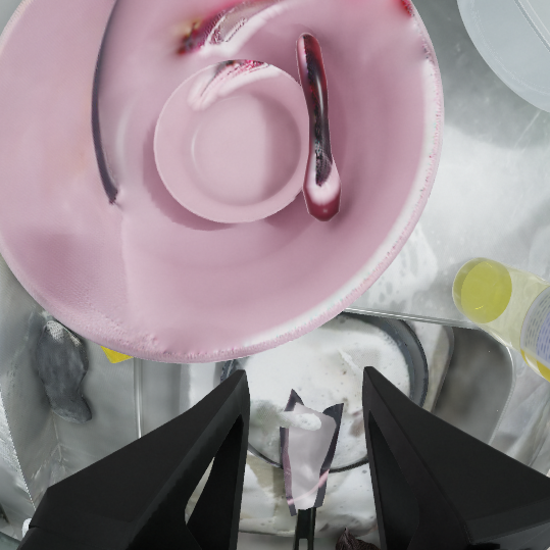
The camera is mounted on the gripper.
Quick sanity check: the kitchen utensil near x=303, y=453 more than 10 inches out from the camera?
a: No b: Yes
b
What's the distance to the red utensil near x=321, y=163 from the camera position?
a: 9.2 inches b: 13.4 inches
a
What's the distance from my viewpoint to the small pink bowl near x=204, y=129?
a: 11.5 inches b: 24.8 inches c: 53.4 inches d: 5.4 inches
a
the depth at the spot at x=287, y=84?
a: 15.4 inches b: 9.7 inches
b
How far away from the viewer does the spot at x=232, y=105 sit?
a: 22.2 inches b: 11.4 inches c: 43.6 inches
b
distance from the spot at x=450, y=376 to the kitchen utensil near x=303, y=453?
a: 3.1 inches b: 17.6 inches c: 9.8 inches d: 5.5 inches
c
Which of the spot at x=54, y=21 and the spot at x=450, y=376 is the camera farther from?
a: the spot at x=450, y=376 b: the spot at x=54, y=21
a
How far into the scene is the spot at x=78, y=204, counting from the camera?
a: 24.8 inches b: 10.0 inches c: 15.7 inches
b
